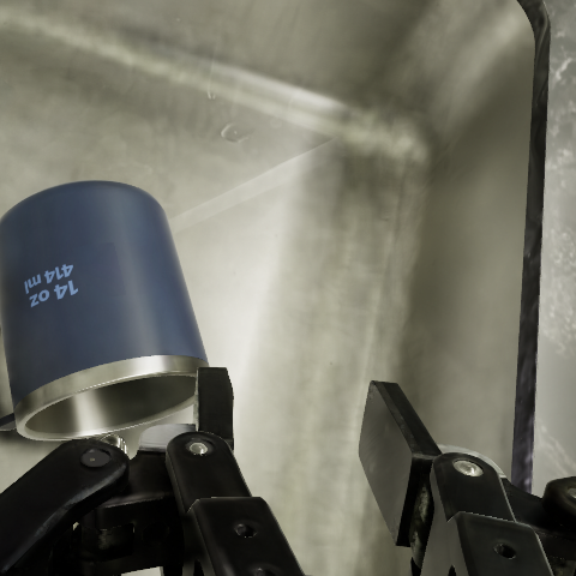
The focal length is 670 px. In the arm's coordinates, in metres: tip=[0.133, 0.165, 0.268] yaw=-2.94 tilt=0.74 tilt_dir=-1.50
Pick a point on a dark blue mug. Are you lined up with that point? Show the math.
Dark blue mug: pixel (124, 330)
Where the gripper would land if it went straight down: (184, 497)
Gap right in the image ≈ -0.042 m
Gap up in the image ≈ 0.051 m
Image right, in the arm's axes = (cos(yaw), sin(yaw)) = (cos(-2.94), sin(-2.94)) = (-0.980, -0.200)
Image up, in the arm's axes = (-sin(yaw), cos(yaw)) = (0.200, -0.980)
Move = gap right × image right + gap up × image up = -0.042 × (-0.980, -0.200) + 0.051 × (0.200, -0.980) = (0.051, -0.042) m
New position = tip + move = (0.133, 0.165) + (0.051, -0.042) = (0.184, 0.123) m
Distance to move = √(0.051² + (-0.042)²) = 0.066 m
Lined up (within 0.02 m)? 0.066 ≥ 0.02, so no
